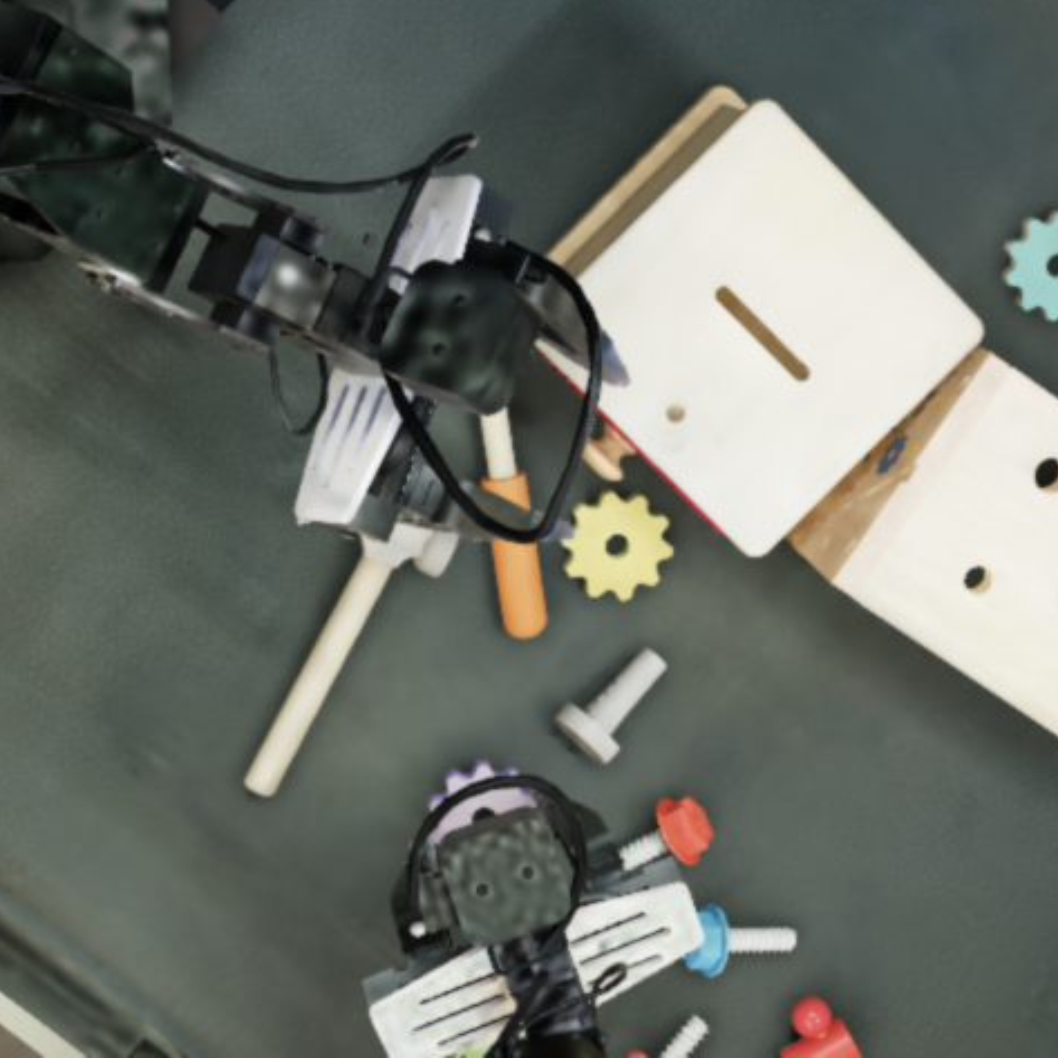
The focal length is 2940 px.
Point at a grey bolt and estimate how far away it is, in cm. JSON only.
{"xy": [618, 698], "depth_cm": 141.8}
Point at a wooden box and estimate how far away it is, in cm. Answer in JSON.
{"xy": [743, 401], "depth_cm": 131.1}
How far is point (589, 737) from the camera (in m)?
1.403
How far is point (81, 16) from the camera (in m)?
1.296
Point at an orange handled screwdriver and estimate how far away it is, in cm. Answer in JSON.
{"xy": [522, 602], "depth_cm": 139.8}
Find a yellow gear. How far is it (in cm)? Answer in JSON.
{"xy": [616, 511], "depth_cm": 141.3}
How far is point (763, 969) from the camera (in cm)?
148.1
